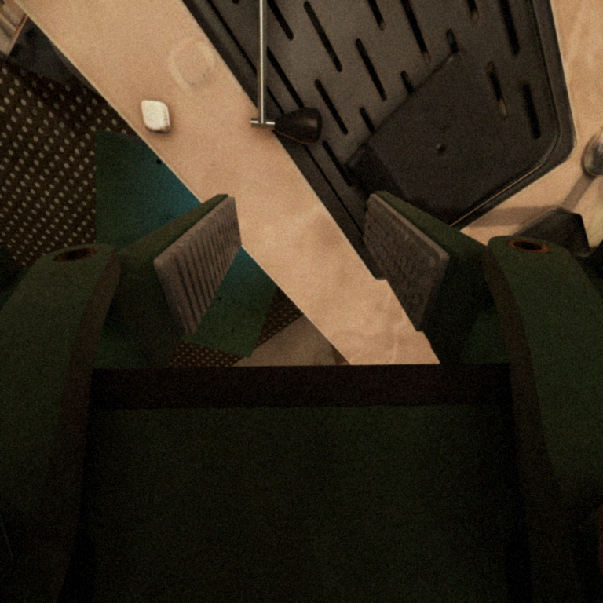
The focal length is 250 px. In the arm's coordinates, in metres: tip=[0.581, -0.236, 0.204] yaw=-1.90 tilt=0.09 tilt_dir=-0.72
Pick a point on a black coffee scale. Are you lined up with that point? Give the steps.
Black coffee scale: at (425, 152)
Going straight down, the gripper lands at: (297, 191)
Offset right in the picture ≈ 0.101 m
Offset up in the picture ≈ 0.028 m
Picture right, in the arm's axes = (cos(yaw), sin(yaw)) = (cos(-1.90), sin(-1.90)) = (-0.323, -0.946)
Picture up, in the arm's axes = (-sin(yaw), cos(yaw)) = (0.946, -0.323)
Move = offset right × picture right + offset up × picture up = 0.101 × (-0.323, -0.946) + 0.028 × (0.946, -0.323) = (-0.006, -0.105) m
New position = tip + move = (0.581, -0.236) + (-0.006, -0.105) = (0.575, -0.341) m
Distance to move = √((-0.006)² + (-0.105)²) = 0.105 m
Lined up (within 0.02 m)? 0.105 ≥ 0.02, so no
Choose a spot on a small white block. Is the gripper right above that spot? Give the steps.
Small white block: at (151, 108)
Going straight down, the gripper lands at: (297, 191)
Offset right in the picture ≈ -0.105 m
Offset up in the picture ≈ 0.059 m
Picture right, in the arm's axes = (cos(yaw), sin(yaw)) = (cos(-1.90), sin(-1.90)) = (-0.323, -0.946)
Picture up, in the arm's axes = (-sin(yaw), cos(yaw)) = (0.946, -0.323)
Move = offset right × picture right + offset up × picture up = -0.105 × (-0.323, -0.946) + 0.059 × (0.946, -0.323) = (0.090, 0.080) m
New position = tip + move = (0.581, -0.236) + (0.090, 0.080) = (0.671, -0.156) m
Distance to move = √(0.090² + 0.080²) = 0.120 m
Lined up (within 0.02 m)? 0.120 ≥ 0.02, so no
